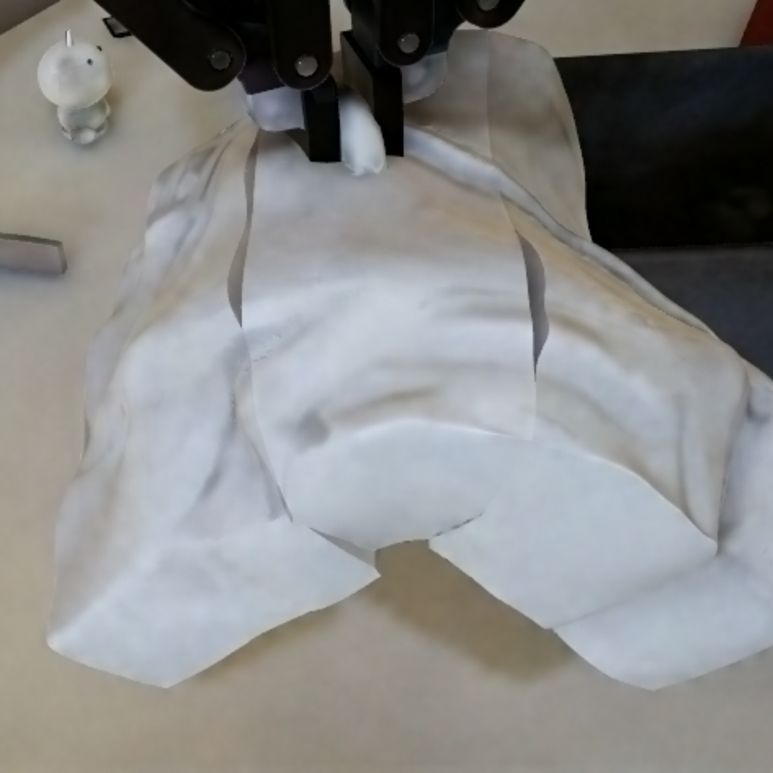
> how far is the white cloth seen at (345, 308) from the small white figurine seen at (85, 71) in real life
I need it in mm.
544 mm
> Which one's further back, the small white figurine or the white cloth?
The small white figurine, by depth.
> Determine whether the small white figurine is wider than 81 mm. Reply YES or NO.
NO
